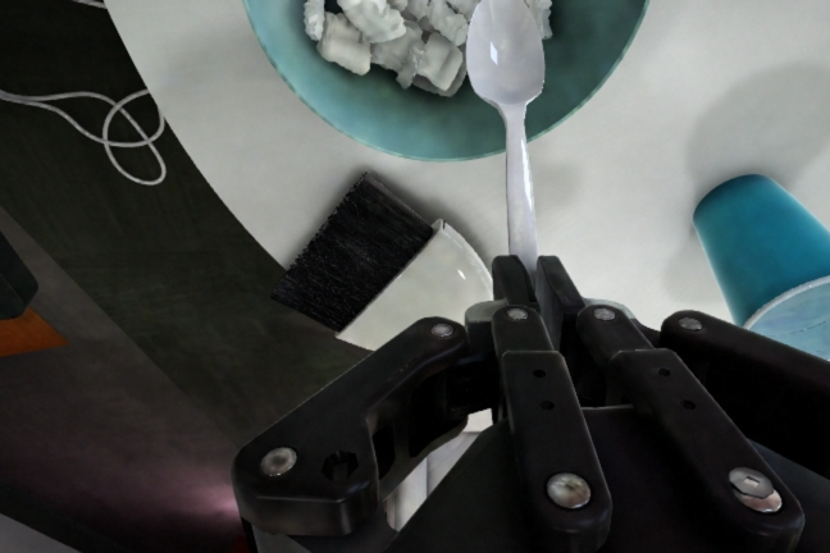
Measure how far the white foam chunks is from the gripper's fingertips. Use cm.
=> 17.2cm
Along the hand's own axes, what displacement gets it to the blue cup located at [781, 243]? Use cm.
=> Right: 18.4cm / down: 4.6cm / forward: 13.8cm
